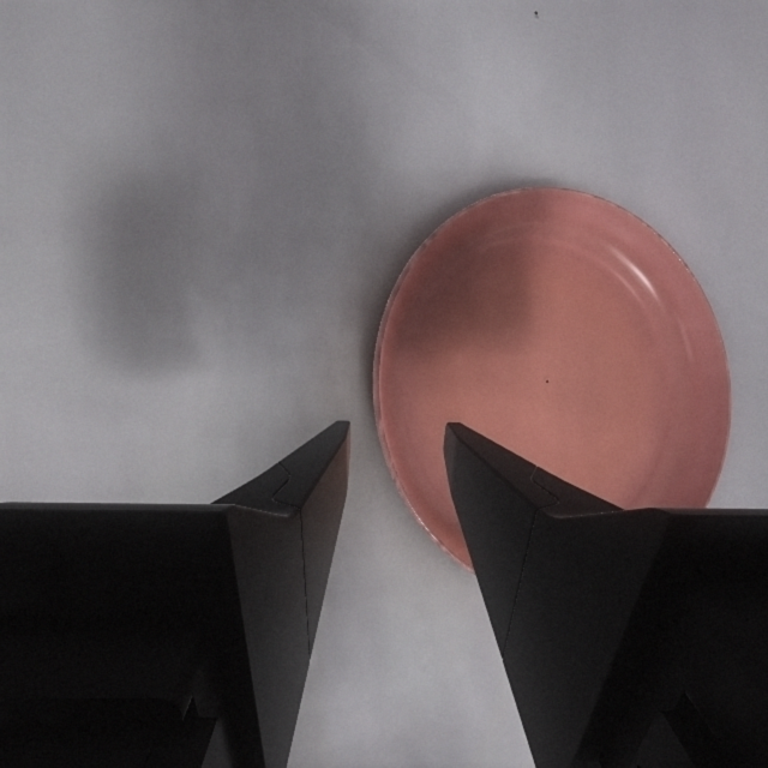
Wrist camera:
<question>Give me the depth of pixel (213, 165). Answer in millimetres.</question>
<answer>approx. 170mm</answer>
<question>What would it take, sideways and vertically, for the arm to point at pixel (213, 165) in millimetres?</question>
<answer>83mm left, then 91mm up</answer>
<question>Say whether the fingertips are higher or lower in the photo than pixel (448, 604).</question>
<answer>higher</answer>
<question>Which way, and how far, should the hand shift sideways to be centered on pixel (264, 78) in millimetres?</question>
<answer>60mm left</answer>
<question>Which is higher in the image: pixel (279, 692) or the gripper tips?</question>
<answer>the gripper tips</answer>
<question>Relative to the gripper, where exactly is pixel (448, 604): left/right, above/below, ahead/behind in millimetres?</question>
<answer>29mm right, then 113mm down, then 31mm forward</answer>
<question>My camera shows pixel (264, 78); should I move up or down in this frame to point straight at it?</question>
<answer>up</answer>
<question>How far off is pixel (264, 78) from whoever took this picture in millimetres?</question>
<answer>approx. 178mm</answer>
